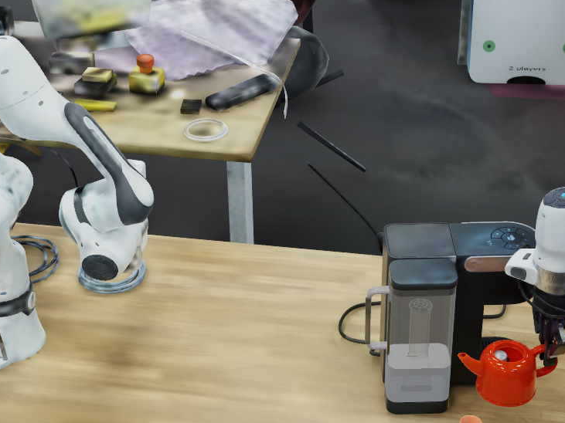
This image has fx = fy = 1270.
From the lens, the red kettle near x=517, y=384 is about 2.3 meters away.
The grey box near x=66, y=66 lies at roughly 3.5 meters from the camera.
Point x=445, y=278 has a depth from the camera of 2.3 meters.
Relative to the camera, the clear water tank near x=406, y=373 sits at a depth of 2.4 meters.
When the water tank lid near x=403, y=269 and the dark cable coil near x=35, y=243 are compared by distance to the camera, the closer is the water tank lid.
